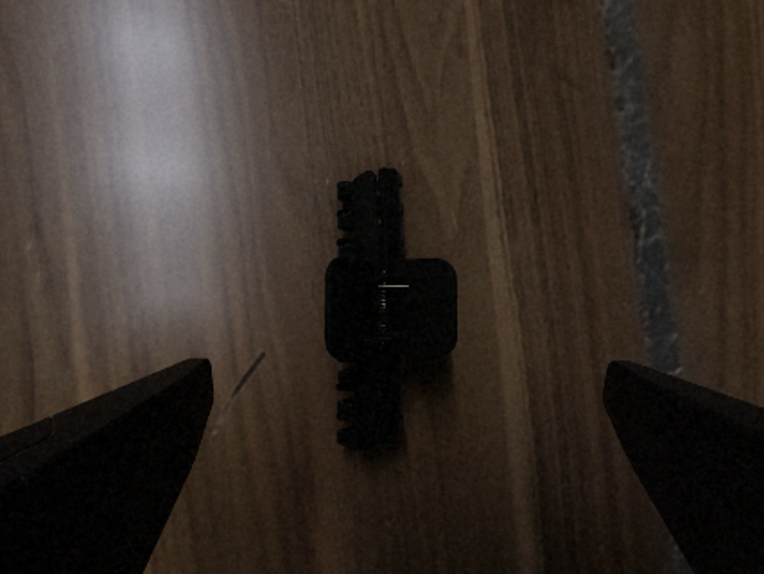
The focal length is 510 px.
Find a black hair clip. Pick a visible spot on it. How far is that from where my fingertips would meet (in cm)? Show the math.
Where the fingertips would meet: pixel (409, 383), depth ≈ 11.0 cm
Black hair clip: pixel (370, 311), depth ≈ 17.7 cm
Ahead = object depth − fingertip depth = 17.7 − 11.0 = 6.7 cm
Right of the fingertips ≈ -1.0 cm
Down from the fingertips ≈ -1.3 cm
Total distance = √(ahead² + right² + down²) = √(6.7² + (-1.0)² + (-1.3)²) = 6.9 cm
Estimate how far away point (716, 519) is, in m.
0.078
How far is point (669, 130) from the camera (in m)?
0.250
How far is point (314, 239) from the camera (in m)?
0.214
